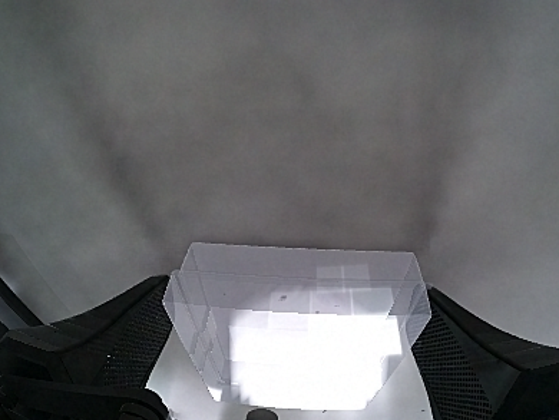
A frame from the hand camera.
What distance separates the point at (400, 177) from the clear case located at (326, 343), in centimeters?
About 6.3 centimeters apart.
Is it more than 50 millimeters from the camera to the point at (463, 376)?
yes
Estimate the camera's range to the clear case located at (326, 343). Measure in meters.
Depth: 0.107 meters.
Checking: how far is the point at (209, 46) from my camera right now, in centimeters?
Close to 7.6 centimeters.
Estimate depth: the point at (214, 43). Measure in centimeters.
7.6 centimeters.
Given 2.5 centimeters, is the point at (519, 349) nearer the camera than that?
no
